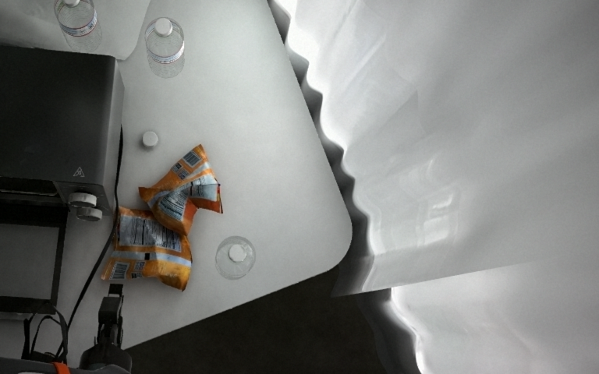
Input: Could you estimate how far the orange snack bag @ (185,188) is from the camera?
a) 3 feet b) 5 feet
Output: b)
Input: I'd like the distance from the camera to the clear water bottle @ (83,18).
a) 8 feet b) 4 feet
Output: b)
Input: Distance from the clear water bottle @ (83,18) to the orange snack bag @ (185,188)?
a) 1 foot b) 2 feet
Output: a)
Input: Taking the black power cord @ (98,262) as the reference, how far behind it is the spot at (371,337) in depth?
a) 3 feet b) 4 feet c) 6 feet d) 9 feet
Output: a)
Input: depth from camera for the spot at (317,135)
a) 3 feet b) 2 feet c) 5 feet
Output: c)
Input: Estimate how far from the lens the spot at (198,125) is.
a) 24 feet b) 11 feet c) 5 feet
Output: c)
